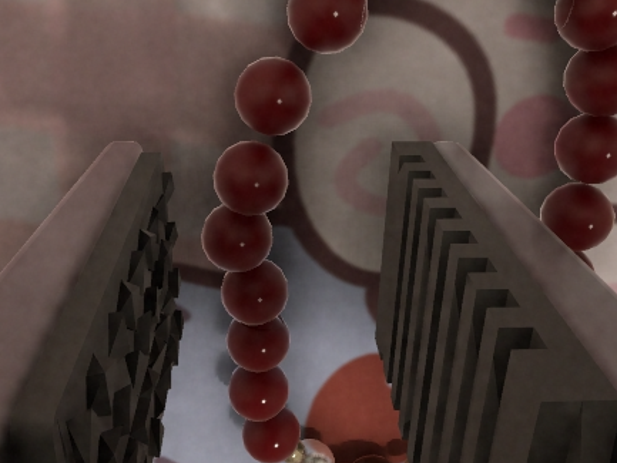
The distance from the camera to the dark red bead bracelet @ 257,298 is 7.3 centimeters.
The distance from the camera to point 230,268 is 7.1 centimeters.
The distance from the camera to point 489,288 is 4.0 centimeters.
The distance from the camera to point 238,146 is 6.7 centimeters.
The distance from the camera to point 381,315 is 7.1 centimeters.
The distance from the camera to point 415,143 is 6.4 centimeters.
The nearer to the camera, of point 261,419 and point 0,445, is point 0,445.
